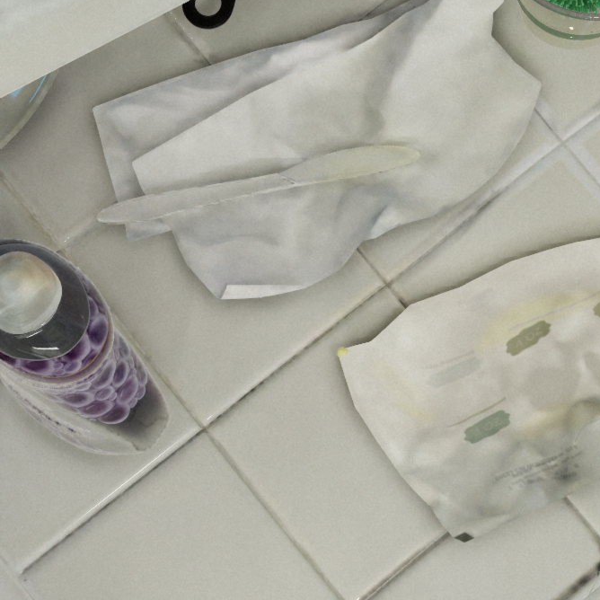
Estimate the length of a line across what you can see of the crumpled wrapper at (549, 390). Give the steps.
Physical span: about 11.1 cm
Edges: (494, 269), (591, 483)
Span in the image = sqrt((591 - 494)^2 + (483 - 269)^2) = 235 px
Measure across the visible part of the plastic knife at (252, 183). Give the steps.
Physical span: about 15.6 cm
Edges: (97, 215), (416, 150)
Span in the image = sqrt((416 - 97)^2 + (215 - 150)^2) = 326 px
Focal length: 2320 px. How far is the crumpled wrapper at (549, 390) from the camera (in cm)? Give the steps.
Distance = focal length * physical span / span in the image = 2320 * 11.1 / 235 = 109.6 cm
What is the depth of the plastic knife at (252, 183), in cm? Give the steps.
Distance = focal length * physical span / span in the image = 2320 * 15.6 / 326 = 111.0 cm
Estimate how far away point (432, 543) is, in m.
1.088
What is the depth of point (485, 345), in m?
1.102
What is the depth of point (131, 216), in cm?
111.6
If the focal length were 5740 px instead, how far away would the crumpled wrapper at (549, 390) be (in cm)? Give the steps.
Distance = focal length * physical span / span in the image = 5740 * 11.1 / 235 = 271.1 cm
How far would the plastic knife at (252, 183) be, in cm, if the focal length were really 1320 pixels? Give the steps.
Distance = focal length * physical span / span in the image = 1320 * 15.6 / 326 = 63.2 cm
